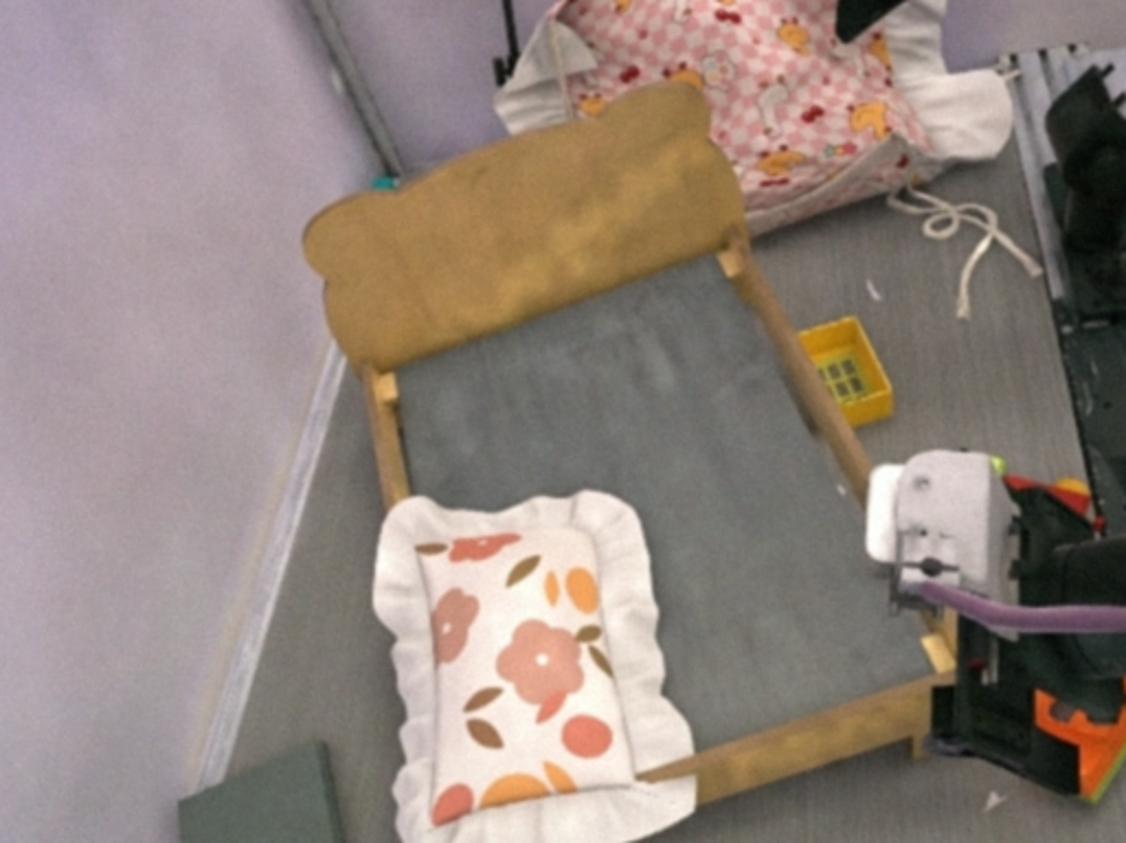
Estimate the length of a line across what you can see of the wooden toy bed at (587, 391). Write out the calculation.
True size ≈ 54.2 cm
Edge pixels: (471, 151), (775, 779)
Size in the image = √((775 − 471)² + (779 − 151)²) = 698 px
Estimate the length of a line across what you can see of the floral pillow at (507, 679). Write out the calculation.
True size ≈ 19.1 cm
Edge pixels: (399, 690), (662, 664)
Size in the image = √((662 − 399)² + (690 − 664)²) = 264 px
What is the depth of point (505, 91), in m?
1.114
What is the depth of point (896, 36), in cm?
102.6
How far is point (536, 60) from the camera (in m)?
1.088
